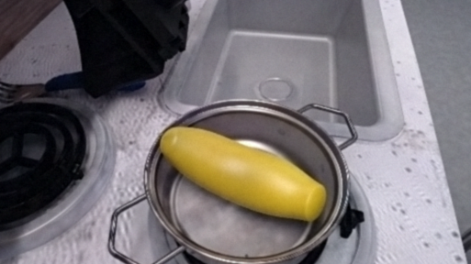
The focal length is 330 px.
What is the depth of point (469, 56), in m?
1.251
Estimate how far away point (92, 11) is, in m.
0.212
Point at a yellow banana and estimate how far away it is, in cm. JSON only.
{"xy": [222, 175], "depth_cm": 16.3}
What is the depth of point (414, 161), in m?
0.217
